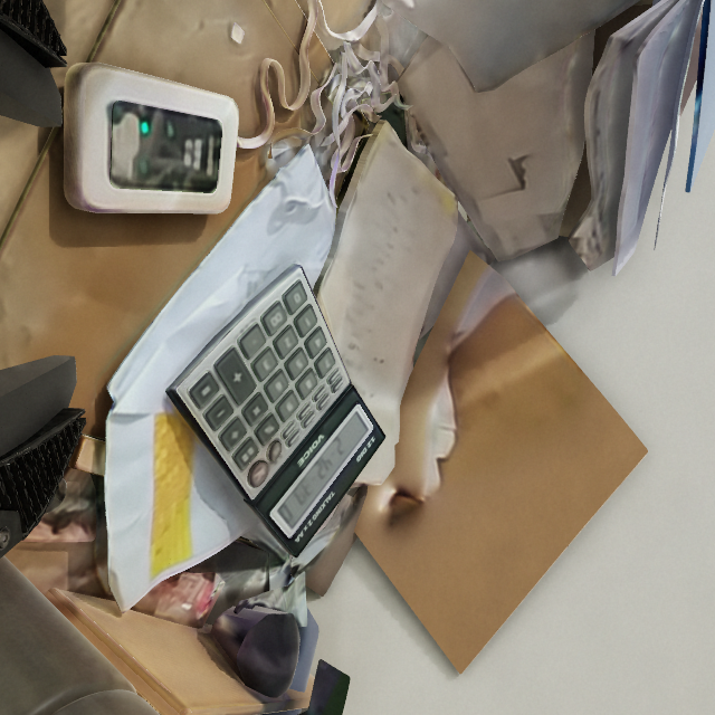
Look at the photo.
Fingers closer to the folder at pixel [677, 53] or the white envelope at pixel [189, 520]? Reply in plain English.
Should be the white envelope.

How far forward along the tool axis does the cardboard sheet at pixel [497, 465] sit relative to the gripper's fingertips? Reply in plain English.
I'd say 0.312 m.

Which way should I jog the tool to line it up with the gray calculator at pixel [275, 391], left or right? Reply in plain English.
Right.

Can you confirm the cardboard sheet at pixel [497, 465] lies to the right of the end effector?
yes

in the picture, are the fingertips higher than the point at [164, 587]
Yes.

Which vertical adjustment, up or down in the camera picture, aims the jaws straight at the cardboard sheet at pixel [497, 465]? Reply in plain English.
Head down to aim at the cardboard sheet at pixel [497, 465].

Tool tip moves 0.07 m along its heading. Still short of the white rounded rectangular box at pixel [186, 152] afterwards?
yes

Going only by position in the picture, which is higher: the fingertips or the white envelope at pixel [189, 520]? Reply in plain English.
In the picture, the fingertips appear higher than the white envelope at pixel [189, 520].

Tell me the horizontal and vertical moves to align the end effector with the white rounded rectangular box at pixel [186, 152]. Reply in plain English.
Move 0.008 m to the right and 0.046 m up.

